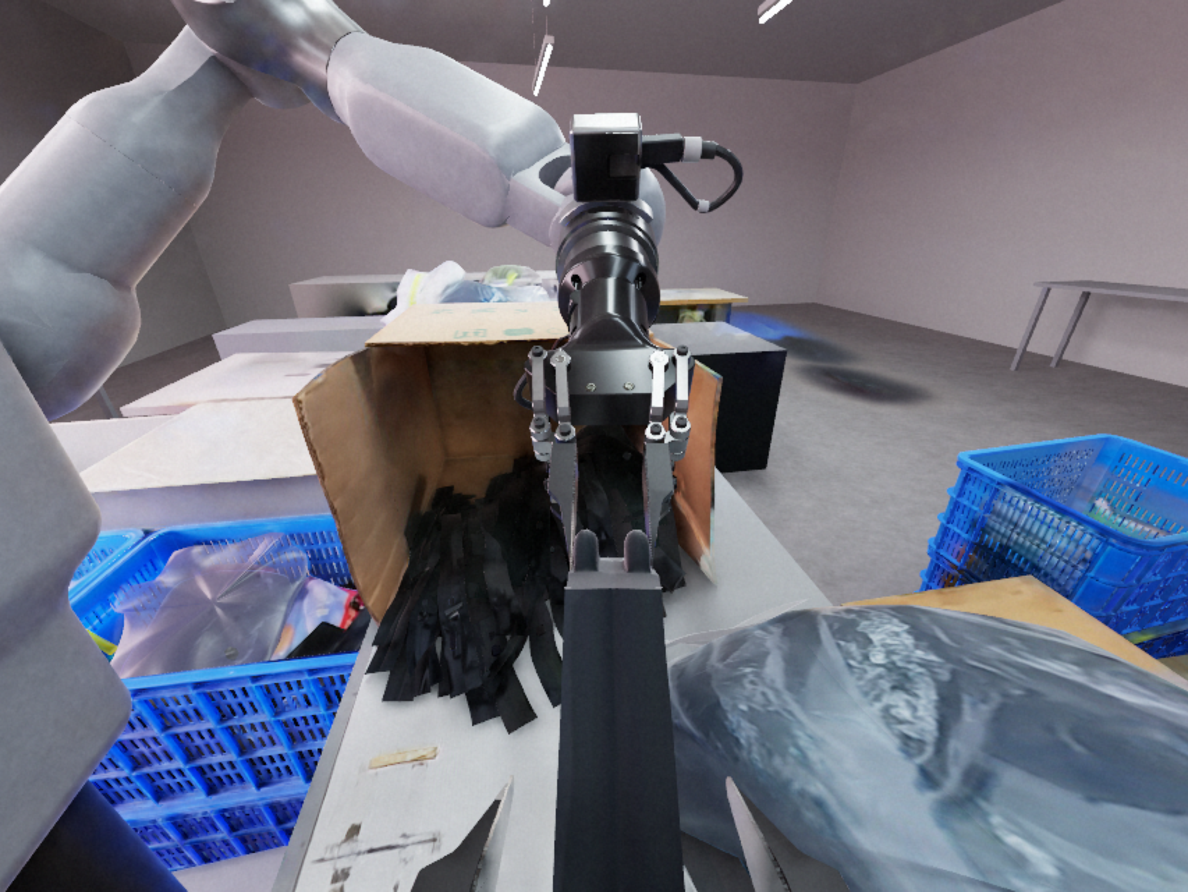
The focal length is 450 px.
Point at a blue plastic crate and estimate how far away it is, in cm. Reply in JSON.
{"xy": [286, 746], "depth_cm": 74.3}
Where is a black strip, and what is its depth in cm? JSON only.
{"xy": [616, 810], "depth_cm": 11.4}
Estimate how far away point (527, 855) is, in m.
0.348
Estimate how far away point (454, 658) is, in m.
0.470
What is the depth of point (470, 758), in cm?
41.1
